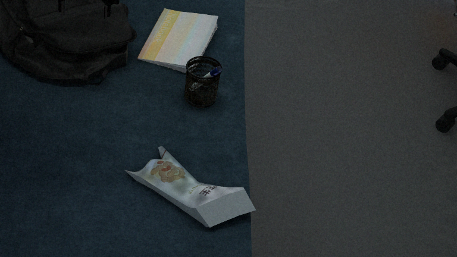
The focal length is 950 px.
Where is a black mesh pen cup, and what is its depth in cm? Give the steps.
Pixel: (196, 99)
Endpoints: (201, 107), (204, 55)
Size in pixels = √((204 − 201)² + (107 − 55)²) = 52 px
True size ≈ 12.8 cm
Distance from the camera = focal length × true size / size in pixels = 950 × 12.8 / 52 = 233.8 cm
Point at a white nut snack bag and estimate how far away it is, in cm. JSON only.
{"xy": [225, 204], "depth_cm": 205.0}
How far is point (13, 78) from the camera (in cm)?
234.6
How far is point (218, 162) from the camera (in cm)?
220.5
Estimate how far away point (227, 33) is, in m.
2.581
